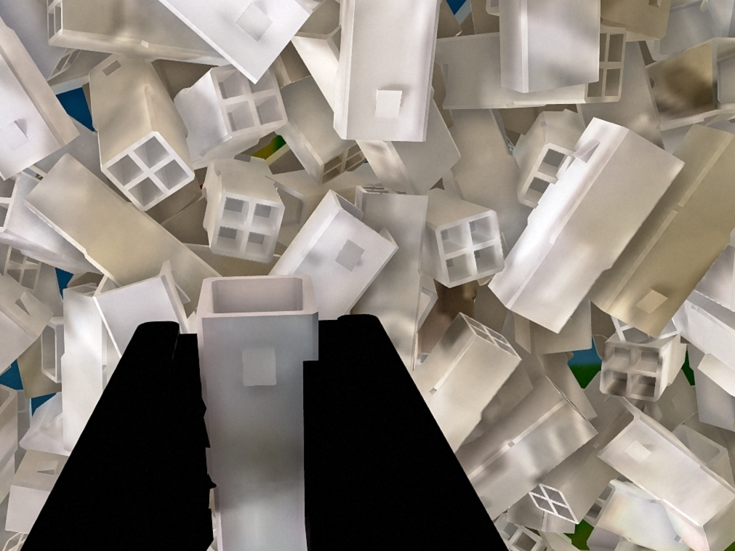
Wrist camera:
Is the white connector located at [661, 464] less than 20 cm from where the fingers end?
yes

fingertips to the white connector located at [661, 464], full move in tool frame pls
right 6.6 cm; down 3.6 cm; forward 3.9 cm

